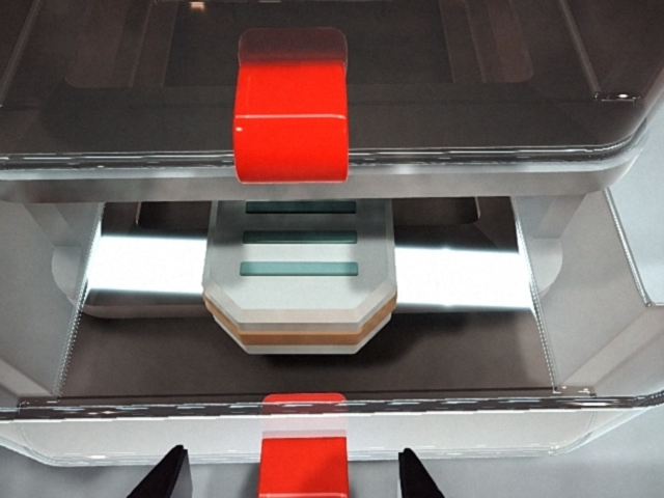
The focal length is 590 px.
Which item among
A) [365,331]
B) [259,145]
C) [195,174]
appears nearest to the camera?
[259,145]

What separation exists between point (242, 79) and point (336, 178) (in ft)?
0.06

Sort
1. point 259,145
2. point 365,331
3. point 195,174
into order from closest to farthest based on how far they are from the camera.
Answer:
point 259,145 < point 195,174 < point 365,331

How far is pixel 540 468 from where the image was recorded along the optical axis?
13.3cm

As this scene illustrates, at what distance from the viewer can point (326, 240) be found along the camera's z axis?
5.01 inches

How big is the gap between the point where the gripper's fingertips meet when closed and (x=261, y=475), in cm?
1.0

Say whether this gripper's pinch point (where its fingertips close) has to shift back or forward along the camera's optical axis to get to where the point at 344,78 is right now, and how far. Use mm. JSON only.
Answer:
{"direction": "back", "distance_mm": 25}

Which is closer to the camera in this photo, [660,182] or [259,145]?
[259,145]

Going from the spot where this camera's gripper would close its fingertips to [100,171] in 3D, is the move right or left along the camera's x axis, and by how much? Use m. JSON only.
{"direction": "left", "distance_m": 0.034}

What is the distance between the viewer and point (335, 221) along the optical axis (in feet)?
0.43

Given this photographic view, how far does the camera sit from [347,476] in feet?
0.33

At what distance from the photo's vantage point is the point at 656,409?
0.14 metres

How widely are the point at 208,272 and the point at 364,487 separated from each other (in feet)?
0.19

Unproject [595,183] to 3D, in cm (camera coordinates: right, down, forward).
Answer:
(4.8, -1.2, 10.8)

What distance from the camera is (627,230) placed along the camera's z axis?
167 mm

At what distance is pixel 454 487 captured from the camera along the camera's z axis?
0.13m

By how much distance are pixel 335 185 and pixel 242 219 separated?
0.107 ft

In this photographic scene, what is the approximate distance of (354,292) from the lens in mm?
122

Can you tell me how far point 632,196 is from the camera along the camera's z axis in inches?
6.83

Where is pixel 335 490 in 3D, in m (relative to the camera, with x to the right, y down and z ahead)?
(0.001, 0.040, 0.098)

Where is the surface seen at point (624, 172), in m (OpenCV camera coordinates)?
(0.055, -0.014, 0.111)

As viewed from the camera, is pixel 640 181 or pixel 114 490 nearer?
pixel 114 490

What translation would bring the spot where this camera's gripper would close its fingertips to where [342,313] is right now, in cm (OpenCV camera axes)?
(0.9, -2.8, 1.2)

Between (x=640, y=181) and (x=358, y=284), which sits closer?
(x=358, y=284)

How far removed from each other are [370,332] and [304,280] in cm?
2.2

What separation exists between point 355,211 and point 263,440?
2.09 inches

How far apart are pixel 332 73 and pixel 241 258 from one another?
0.178 feet
